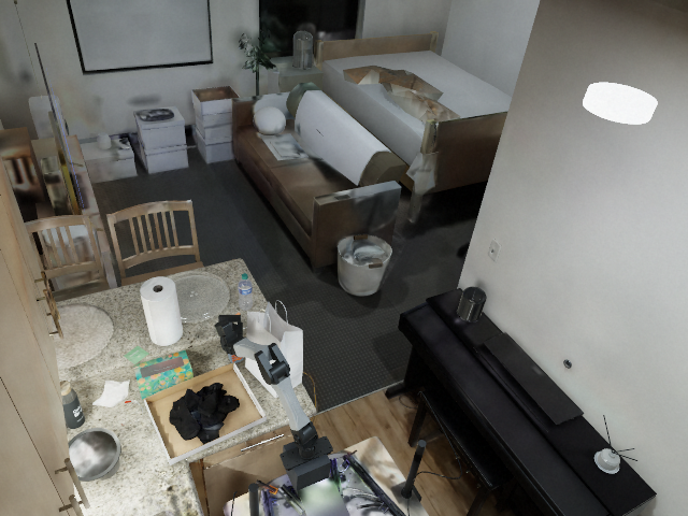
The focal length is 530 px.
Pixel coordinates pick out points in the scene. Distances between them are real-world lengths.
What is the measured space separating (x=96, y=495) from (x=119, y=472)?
105 mm

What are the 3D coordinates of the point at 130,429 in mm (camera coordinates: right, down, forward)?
(-861, 692, 2144)

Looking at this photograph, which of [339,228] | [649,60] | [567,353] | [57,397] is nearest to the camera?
[57,397]

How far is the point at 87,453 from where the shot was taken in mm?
1919

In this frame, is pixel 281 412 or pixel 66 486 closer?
pixel 66 486

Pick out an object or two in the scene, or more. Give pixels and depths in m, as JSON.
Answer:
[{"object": "hamper", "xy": [376, 274], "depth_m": 4.012}, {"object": "shallow cardboard tray", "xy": [241, 388], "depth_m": 2.339}, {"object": "chair", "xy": [71, 294], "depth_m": 2.961}, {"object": "white paper towel roll", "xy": [167, 328], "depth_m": 2.279}]

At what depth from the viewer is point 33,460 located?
3.206 ft

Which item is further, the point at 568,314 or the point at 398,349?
the point at 398,349

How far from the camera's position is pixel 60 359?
223.3cm

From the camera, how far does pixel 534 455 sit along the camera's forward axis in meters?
2.326

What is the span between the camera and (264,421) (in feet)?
7.300

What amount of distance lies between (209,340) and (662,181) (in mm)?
1929

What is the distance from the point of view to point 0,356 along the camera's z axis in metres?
0.925

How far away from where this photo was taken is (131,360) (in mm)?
2264

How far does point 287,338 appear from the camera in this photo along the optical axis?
7.217ft

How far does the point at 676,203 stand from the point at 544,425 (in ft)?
3.681

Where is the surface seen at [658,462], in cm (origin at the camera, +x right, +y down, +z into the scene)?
(129.0, 84.0, 218.1)

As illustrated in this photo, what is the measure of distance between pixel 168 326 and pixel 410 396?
1765 millimetres
